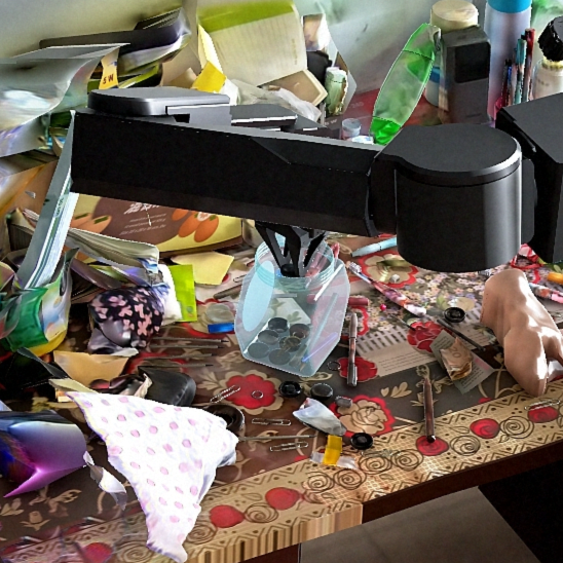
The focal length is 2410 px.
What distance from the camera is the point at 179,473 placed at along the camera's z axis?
2643mm

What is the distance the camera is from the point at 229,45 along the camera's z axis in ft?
9.933

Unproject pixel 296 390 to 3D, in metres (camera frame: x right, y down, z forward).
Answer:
(0.017, 0.128, 2.823)

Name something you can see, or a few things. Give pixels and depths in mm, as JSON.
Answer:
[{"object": "shiny purple container", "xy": [38, 450], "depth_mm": 2675}, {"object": "white plastic wrapper", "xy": [312, 419], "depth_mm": 2781}, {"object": "clear blue plastic jar", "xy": [283, 330], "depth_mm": 2793}, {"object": "white polka dot cloth", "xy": [173, 482], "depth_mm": 2631}]

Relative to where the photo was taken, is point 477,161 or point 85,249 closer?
point 477,161

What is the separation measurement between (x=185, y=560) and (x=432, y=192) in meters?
0.539

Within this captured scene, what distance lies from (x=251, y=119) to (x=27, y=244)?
45.1cm

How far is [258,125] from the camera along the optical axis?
8.499 feet

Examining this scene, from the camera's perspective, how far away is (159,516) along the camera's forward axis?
2564mm

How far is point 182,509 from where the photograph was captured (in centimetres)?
259.7

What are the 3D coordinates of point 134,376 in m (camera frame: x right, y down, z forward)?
(-0.171, 0.110, 2.789)

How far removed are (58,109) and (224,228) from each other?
0.903ft

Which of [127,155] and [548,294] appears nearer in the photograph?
[127,155]

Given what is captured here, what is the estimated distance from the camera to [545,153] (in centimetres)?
227.6

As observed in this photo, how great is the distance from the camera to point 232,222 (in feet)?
9.949

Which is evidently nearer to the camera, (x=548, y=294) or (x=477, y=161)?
(x=477, y=161)

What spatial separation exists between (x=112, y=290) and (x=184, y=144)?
1.840 feet

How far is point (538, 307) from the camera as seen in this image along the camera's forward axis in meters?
2.875
